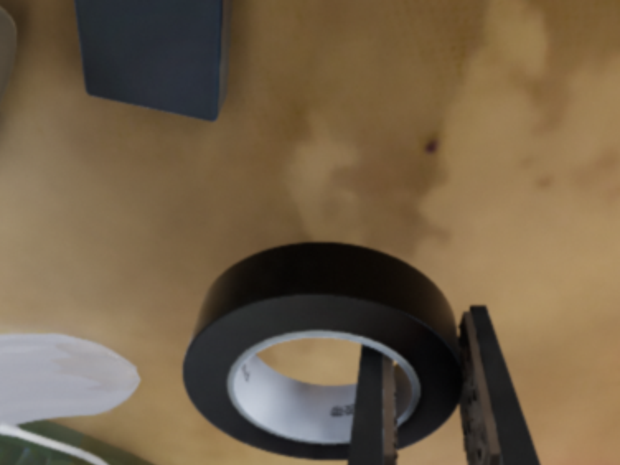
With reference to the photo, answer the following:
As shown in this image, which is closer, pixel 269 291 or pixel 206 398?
pixel 269 291

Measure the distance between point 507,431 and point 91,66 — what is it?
0.122 meters

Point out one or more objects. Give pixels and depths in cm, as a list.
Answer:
- black tape roll [264,406]: 15.3 cm

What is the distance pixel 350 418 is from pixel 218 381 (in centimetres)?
4.1

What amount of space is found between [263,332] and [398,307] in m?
0.031

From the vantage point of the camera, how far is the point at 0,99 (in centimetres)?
16.0

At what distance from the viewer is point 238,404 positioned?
0.144 metres

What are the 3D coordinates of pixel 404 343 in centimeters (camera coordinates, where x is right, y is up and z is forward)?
(2.2, -2.5, 12.4)

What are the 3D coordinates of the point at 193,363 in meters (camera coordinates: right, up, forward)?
(-0.027, -0.031, 0.135)

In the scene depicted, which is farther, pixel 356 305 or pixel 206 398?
pixel 206 398

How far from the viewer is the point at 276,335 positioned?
0.125 m

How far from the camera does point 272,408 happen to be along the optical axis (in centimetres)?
15.4

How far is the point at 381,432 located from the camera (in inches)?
4.31

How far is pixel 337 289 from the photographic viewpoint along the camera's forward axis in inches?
4.66

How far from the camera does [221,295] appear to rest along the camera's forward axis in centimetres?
13.0

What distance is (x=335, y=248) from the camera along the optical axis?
128 millimetres

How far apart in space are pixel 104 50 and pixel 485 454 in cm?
12.0
